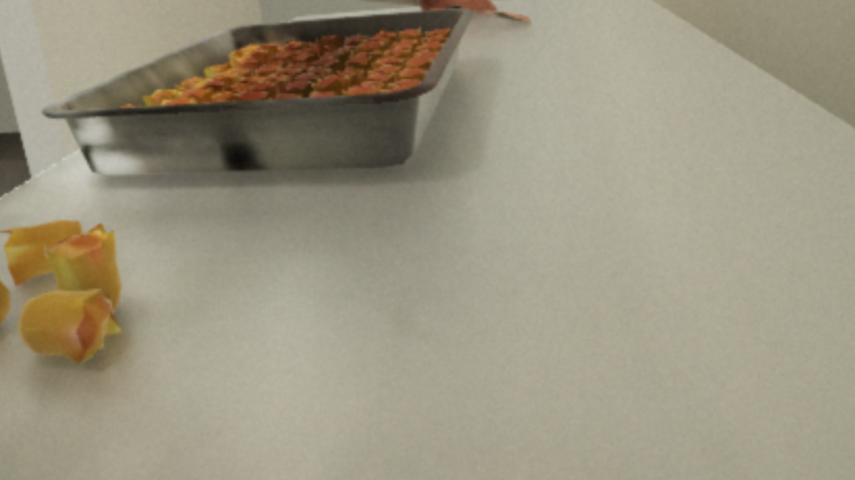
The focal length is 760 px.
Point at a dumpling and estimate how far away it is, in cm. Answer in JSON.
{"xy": [67, 312], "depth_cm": 31.6}
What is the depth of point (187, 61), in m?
0.754
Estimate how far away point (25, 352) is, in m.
0.332
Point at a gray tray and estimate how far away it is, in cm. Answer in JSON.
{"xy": [345, 121], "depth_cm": 49.8}
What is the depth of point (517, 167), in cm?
49.2
